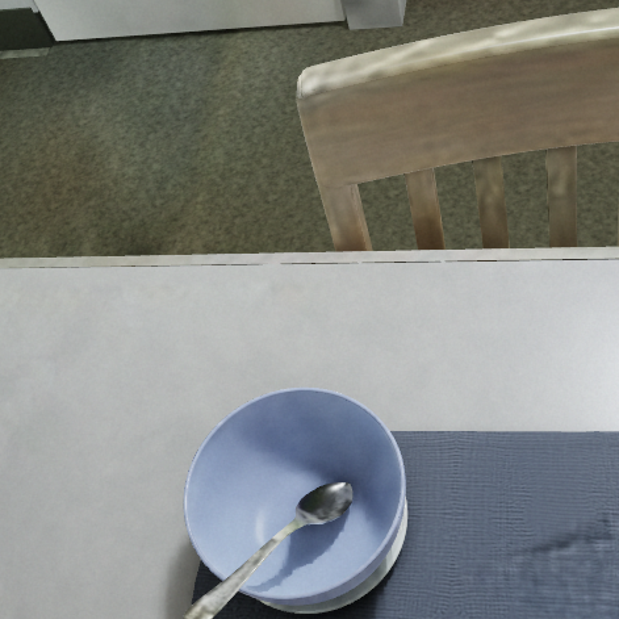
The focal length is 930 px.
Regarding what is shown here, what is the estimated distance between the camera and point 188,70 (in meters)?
2.16

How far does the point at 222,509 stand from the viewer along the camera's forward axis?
65.9 cm

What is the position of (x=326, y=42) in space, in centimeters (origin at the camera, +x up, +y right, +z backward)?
(59.9, 3.8, -211.1)

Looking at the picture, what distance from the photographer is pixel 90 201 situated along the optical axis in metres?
1.99

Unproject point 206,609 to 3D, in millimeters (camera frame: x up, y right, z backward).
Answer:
(-183, -63, -561)

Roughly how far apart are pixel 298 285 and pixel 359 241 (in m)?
0.08

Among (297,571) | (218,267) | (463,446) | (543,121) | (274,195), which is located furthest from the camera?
(274,195)

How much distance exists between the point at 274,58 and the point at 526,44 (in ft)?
4.77

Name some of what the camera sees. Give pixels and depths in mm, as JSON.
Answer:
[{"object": "silver spoon", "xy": [320, 504], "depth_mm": 656}]

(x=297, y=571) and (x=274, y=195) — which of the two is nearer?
(x=297, y=571)

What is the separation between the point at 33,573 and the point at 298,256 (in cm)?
34.3

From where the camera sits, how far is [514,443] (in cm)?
68.1

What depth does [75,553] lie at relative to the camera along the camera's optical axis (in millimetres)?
707

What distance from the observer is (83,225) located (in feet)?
6.42

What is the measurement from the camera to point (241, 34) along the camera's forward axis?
218.9 centimetres

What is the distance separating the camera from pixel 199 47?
7.204 ft

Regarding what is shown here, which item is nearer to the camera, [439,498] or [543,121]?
[439,498]

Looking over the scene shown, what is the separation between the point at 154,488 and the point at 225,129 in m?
1.41
